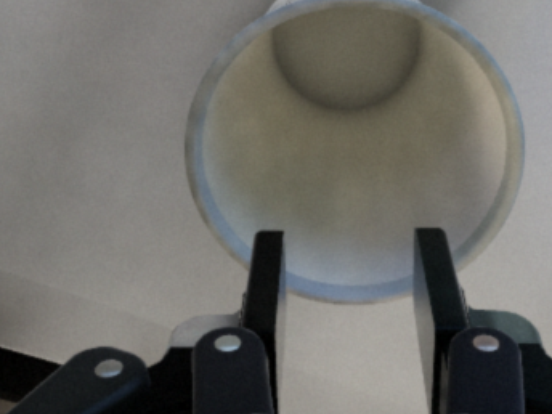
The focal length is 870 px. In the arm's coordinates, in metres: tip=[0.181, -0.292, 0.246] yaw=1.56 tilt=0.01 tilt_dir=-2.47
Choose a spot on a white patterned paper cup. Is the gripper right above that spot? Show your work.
White patterned paper cup: pixel (321, 77)
Where the gripper would land: (346, 48)
Error right in the image ≈ -0.009 m
Error up in the image ≈ -0.012 m
Image right, in the arm's axes = (cos(yaw), sin(yaw)) = (cos(1.56), sin(1.56)) = (0.011, 1.000)
Image up, in the arm's axes = (-sin(yaw), cos(yaw)) = (-1.000, 0.011)
Move = error right × image right + error up × image up = -0.009 × (0.011, 1.000) + (-0.012) × (-1.000, 0.011) = (0.012, -0.009) m
Goal = tip + move = (0.181, -0.292) + (0.012, -0.009) = (0.193, -0.301) m
Distance to move = √(0.012² + (-0.009)²) = 0.015 m
Lined up (within 0.02 m)? 0.015 < 0.02, so yes
